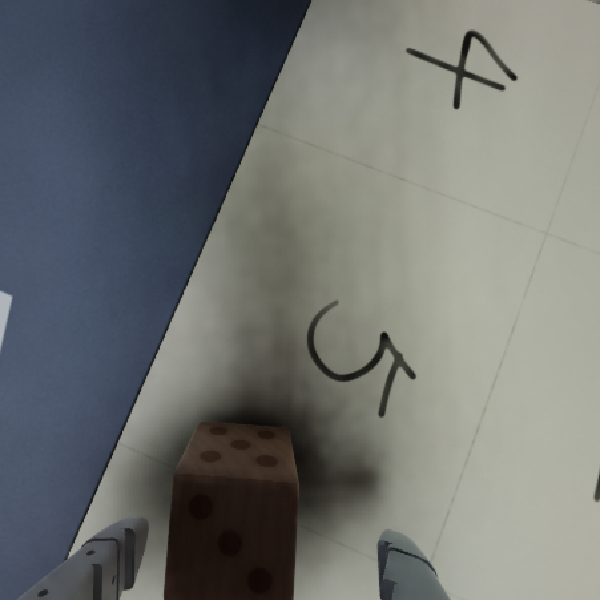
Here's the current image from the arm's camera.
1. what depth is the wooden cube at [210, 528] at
Around 7.4 centimeters
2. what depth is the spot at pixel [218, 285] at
Around 10.1 centimeters
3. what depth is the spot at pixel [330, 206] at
Around 10.5 centimeters
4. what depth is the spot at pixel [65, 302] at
Around 9.4 centimeters
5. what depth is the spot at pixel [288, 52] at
Around 10.1 centimeters
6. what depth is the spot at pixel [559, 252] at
Around 11.5 centimeters
